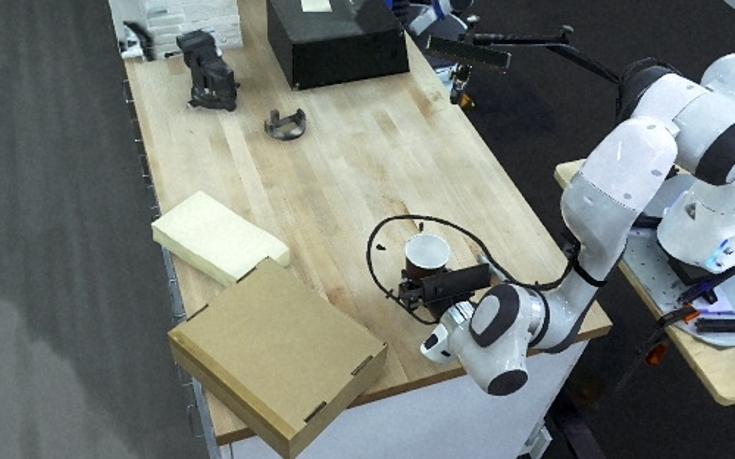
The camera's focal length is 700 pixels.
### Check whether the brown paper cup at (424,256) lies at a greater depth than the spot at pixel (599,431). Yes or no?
No

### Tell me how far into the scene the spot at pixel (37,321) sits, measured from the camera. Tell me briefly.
Roughly 8 feet.

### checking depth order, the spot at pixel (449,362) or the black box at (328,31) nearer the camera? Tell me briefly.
I'd say the spot at pixel (449,362).

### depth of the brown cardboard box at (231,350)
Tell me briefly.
Close to 4 feet.

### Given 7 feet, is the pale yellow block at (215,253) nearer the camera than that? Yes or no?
Yes

